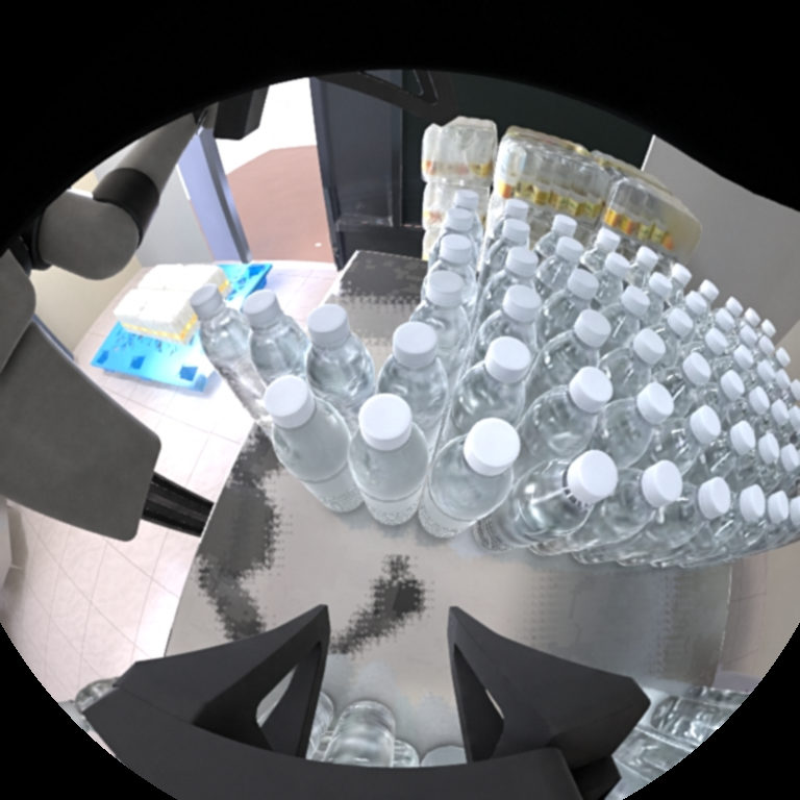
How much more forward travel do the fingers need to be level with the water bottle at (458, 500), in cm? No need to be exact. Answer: Looks like 9 centimeters.
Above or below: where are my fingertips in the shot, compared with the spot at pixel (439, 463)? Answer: In the shot, the fingertips are below the spot at pixel (439, 463).
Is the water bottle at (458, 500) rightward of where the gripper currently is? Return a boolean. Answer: true
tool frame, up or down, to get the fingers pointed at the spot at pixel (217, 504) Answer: In gripper coordinates, the vertical direction toward the spot at pixel (217, 504) is down.
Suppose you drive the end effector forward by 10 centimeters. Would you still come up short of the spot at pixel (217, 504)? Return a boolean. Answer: true
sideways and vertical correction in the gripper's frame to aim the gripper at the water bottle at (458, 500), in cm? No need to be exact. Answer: The gripper should go 4 centimeters right and 2 centimeters up.
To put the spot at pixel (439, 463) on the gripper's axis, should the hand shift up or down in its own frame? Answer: In the end effector's frame, pointing straight at the spot at pixel (439, 463) requires the gripper to move up.
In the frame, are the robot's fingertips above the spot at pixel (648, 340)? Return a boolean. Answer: False.
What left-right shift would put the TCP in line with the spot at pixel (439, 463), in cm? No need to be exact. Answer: Maybe 3 centimeters right.
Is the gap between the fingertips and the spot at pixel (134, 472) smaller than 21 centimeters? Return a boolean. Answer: false
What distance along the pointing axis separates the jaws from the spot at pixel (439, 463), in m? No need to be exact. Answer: 0.10 meters from the fingertips.
